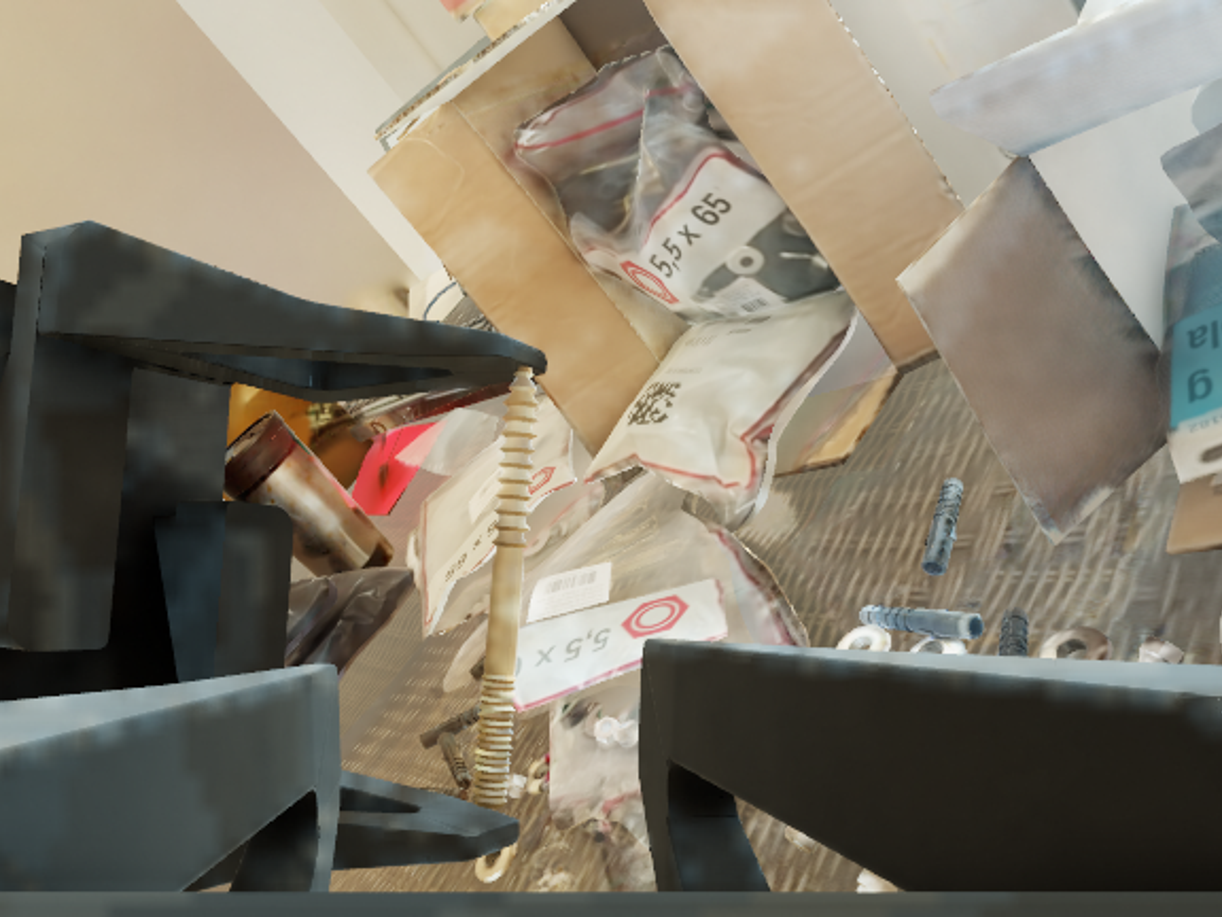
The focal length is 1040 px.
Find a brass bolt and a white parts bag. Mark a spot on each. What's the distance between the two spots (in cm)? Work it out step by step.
Brass bolt: pixel (508, 576), depth: about 15.5 cm
White parts bag: pixel (694, 402), depth: about 58.3 cm
Gap in the image plane: about 12.9 cm
Depth gap = 58.3 - 15.5 = 42.8 cm
Straight-line distance = sqrt(gap in the image plane^2 + depth gap^2) = sqrt(12.9^2 + 42.8^2) = 44.7 cm
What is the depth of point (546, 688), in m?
0.465
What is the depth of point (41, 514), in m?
0.172
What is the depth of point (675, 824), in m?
0.087
